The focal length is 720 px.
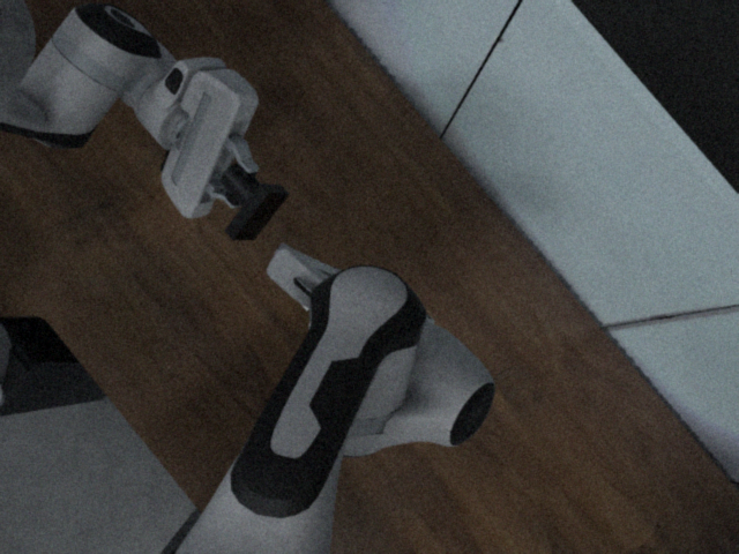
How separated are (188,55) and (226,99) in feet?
1.177

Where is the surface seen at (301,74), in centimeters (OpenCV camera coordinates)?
(-10.8, -32.3, 114.5)

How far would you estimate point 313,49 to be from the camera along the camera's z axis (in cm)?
115.2

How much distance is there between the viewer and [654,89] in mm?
2016

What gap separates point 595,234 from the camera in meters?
0.957

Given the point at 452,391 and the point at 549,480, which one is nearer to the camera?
the point at 452,391

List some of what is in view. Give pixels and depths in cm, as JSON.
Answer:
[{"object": "dark grey peg", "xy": [252, 216], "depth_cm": 85.0}]

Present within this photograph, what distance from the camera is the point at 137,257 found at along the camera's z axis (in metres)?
1.087

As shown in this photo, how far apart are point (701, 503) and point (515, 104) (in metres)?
0.692

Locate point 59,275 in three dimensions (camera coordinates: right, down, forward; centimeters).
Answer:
(-46.3, -0.3, 107.4)

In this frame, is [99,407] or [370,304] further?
[99,407]

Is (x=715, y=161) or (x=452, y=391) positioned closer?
(x=452, y=391)

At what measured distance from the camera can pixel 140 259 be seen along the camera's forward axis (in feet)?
3.568

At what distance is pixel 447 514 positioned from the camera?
3.540 feet

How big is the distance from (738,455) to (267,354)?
71.3 cm

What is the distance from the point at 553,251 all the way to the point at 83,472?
1290 millimetres

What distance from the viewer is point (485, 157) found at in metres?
1.084

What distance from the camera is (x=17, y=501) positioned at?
5.714 ft
